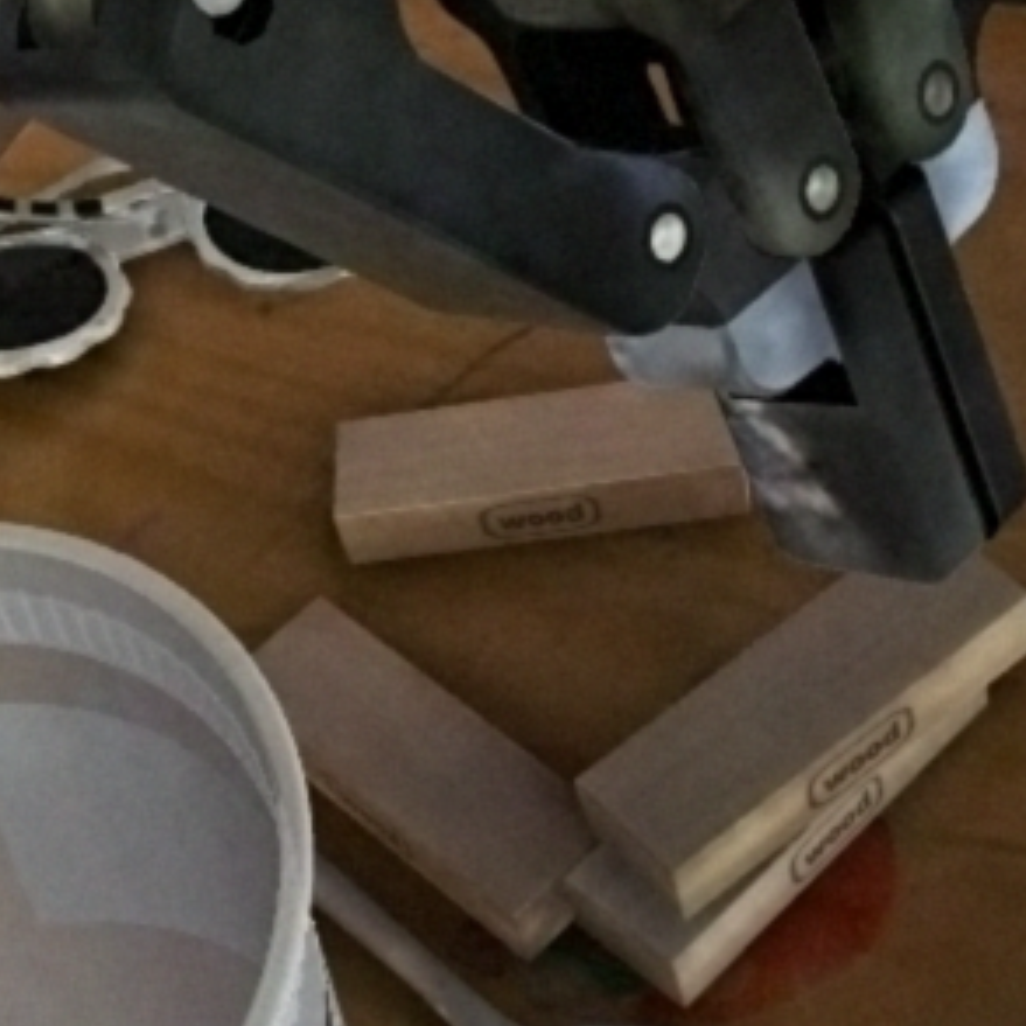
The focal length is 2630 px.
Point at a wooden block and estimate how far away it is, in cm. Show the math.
Location: (639, 442)
Edges: (527, 396), (545, 538)
Size in pixels = √((545 − 527)² + (538 − 396)²) = 143 px
True size ≈ 2.7 cm
Distance from the camera = focal length × true size ÷ size in pixels = 2630 × 2.7 ÷ 143 = 49.7 cm
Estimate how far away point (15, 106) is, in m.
0.20
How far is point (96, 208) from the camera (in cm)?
55.5
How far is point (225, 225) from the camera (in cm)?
56.7
